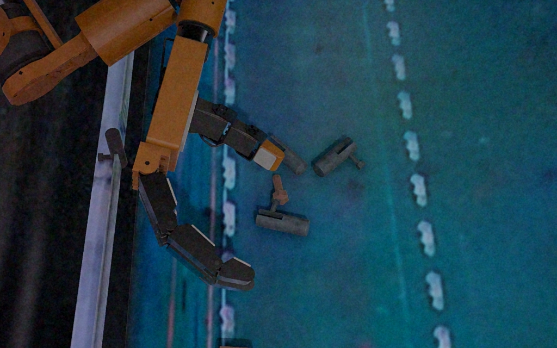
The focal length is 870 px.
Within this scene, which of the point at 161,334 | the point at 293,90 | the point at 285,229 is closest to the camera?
the point at 161,334

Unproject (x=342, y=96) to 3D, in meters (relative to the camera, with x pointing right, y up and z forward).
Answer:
(0.093, 0.112, 1.253)

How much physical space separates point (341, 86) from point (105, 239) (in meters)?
0.412

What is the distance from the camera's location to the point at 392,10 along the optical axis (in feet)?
4.475

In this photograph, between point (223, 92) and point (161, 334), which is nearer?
point (161, 334)

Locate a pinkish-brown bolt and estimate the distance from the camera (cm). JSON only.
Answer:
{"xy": [278, 187], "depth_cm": 113.7}

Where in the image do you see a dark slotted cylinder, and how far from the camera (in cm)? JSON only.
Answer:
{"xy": [117, 144], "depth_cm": 117.4}

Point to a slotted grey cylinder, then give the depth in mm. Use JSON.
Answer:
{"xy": [326, 168], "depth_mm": 1151}

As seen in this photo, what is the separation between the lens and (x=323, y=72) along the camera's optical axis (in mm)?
1284

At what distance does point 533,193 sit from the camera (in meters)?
1.138

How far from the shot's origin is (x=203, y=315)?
1040 mm

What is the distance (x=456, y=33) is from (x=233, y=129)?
457 millimetres

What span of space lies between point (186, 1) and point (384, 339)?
0.453 m

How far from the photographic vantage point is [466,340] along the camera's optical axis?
1.011 metres

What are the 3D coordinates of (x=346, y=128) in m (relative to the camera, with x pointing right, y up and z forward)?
(0.095, 0.065, 1.216)

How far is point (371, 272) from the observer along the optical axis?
1.071m

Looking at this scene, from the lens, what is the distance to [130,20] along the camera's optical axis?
3.365ft

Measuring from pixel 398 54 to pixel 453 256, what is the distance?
1.184 feet

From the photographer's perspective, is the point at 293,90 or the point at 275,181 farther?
the point at 293,90

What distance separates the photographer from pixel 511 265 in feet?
3.517
